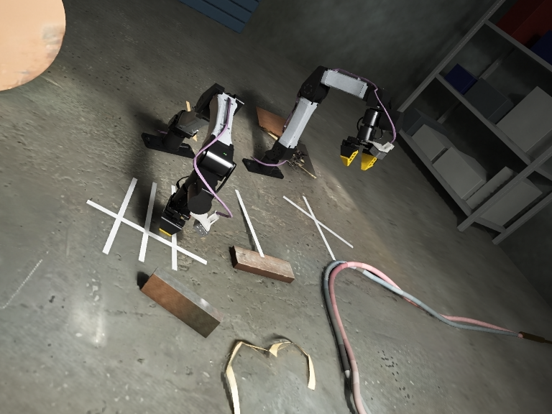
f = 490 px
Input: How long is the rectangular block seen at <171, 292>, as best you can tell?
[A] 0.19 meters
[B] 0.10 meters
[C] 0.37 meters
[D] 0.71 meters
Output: [A] 0.19 meters
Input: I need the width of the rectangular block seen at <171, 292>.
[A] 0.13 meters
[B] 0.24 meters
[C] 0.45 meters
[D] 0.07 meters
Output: [D] 0.07 meters
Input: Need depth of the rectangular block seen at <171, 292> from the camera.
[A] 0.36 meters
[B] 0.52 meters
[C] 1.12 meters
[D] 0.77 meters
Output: [C] 1.12 meters
